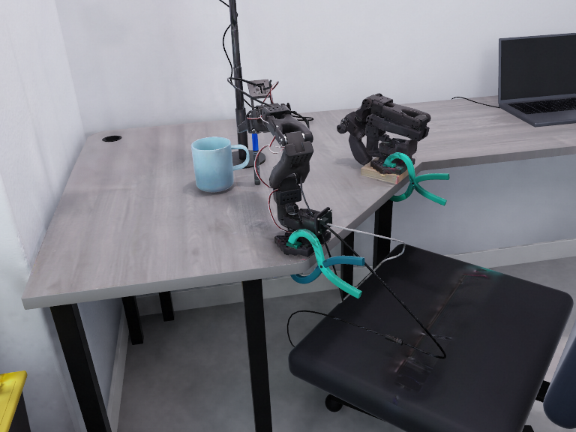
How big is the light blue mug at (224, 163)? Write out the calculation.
True size ≈ 13.3 cm
Opposite edges: (193, 167), (248, 160)
Size in the image = √((248 − 193)² + (167 − 160)²) = 55 px
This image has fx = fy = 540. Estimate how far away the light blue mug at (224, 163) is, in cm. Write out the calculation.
Depth = focal length × true size / size in the image = 540 × 13.3 / 55 = 130.6 cm
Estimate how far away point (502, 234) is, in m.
2.251
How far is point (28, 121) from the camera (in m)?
1.201
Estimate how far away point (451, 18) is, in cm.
179.7
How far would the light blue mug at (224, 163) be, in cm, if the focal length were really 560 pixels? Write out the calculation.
Depth = focal length × true size / size in the image = 560 × 13.3 / 55 = 135.4 cm
